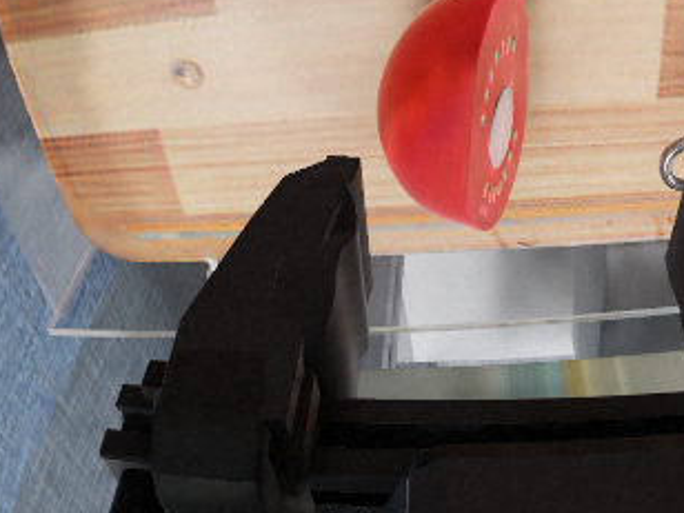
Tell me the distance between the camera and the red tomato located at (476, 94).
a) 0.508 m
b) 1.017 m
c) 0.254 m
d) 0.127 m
d
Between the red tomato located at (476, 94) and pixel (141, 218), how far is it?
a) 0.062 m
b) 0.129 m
b
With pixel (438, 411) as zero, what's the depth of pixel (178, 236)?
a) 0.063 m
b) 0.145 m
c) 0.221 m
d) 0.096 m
b
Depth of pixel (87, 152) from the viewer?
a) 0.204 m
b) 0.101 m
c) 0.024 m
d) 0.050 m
a
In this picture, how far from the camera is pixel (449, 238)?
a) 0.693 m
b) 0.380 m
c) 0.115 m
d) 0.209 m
d
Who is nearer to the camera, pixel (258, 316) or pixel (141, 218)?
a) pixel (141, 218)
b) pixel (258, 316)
b
